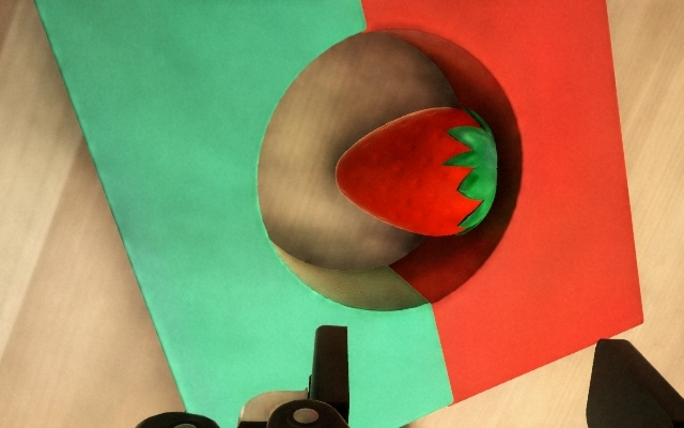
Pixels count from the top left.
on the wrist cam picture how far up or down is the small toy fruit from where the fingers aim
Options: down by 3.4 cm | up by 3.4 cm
up by 3.4 cm
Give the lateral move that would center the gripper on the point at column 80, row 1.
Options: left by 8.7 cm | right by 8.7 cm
left by 8.7 cm
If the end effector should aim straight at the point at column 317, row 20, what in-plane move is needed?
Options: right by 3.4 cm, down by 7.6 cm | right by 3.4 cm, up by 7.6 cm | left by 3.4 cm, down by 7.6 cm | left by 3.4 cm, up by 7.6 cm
left by 3.4 cm, up by 7.6 cm
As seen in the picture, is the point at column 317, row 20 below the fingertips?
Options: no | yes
no
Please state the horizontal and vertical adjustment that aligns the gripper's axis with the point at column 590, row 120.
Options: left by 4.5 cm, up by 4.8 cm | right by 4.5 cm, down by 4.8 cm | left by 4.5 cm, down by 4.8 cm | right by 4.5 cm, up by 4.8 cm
right by 4.5 cm, up by 4.8 cm
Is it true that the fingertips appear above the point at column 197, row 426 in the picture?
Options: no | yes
yes
